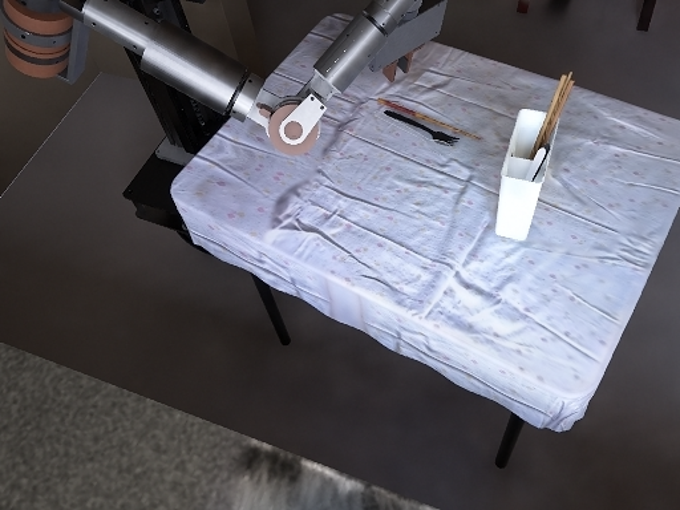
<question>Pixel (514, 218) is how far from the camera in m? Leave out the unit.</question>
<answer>1.07</answer>
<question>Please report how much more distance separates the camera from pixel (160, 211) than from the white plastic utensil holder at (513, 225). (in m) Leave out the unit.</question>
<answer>0.73</answer>
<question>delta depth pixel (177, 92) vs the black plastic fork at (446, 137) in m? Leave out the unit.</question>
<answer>0.36</answer>
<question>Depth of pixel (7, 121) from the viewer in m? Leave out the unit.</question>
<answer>2.26</answer>
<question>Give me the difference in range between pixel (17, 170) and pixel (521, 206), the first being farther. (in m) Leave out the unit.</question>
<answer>1.32</answer>
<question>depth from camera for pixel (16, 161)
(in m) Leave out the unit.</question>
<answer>2.35</answer>
